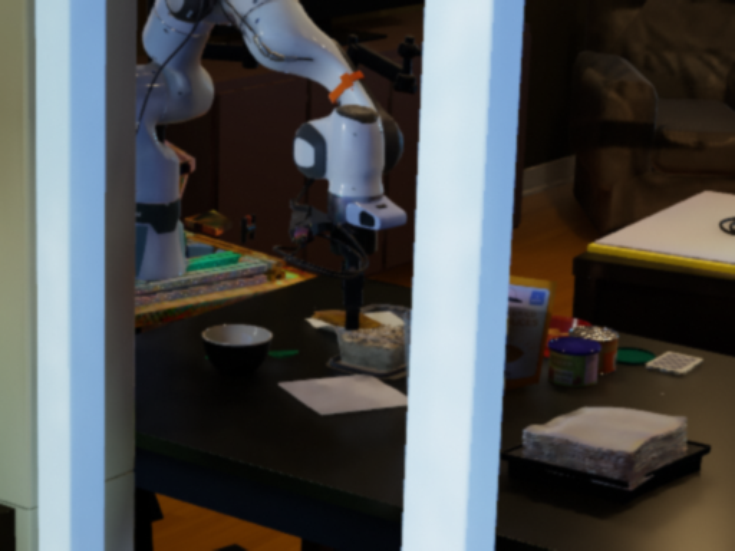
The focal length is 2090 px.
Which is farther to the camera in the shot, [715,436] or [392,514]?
[715,436]

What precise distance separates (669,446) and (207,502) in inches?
27.23

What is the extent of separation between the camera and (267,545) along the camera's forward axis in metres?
4.631

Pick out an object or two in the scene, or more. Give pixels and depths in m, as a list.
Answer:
- small bowl [247,345]: 3.349 m
- clear container lid [345,368]: 3.443 m
- green round lid [636,359]: 3.557 m
- black napkin holder [671,472]: 2.986 m
- white napkin [315,389]: 3.333 m

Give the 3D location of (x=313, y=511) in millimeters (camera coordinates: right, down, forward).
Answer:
(-77, 339, 2997)

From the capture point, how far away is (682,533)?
2.808 meters

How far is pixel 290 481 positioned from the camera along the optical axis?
2.968 meters

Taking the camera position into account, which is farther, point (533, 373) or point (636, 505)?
point (533, 373)

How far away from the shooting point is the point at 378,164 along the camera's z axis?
3260 millimetres

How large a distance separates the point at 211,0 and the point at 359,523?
3.258 feet

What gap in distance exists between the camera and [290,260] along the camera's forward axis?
315.4 centimetres

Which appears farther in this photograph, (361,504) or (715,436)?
(715,436)

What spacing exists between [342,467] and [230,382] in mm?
417

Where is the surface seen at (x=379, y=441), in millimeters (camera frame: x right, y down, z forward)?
(18, 247, 3119)

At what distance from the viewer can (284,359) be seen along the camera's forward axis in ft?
11.469

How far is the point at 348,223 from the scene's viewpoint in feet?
10.729

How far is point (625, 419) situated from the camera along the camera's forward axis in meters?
2.995

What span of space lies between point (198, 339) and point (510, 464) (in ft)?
2.624
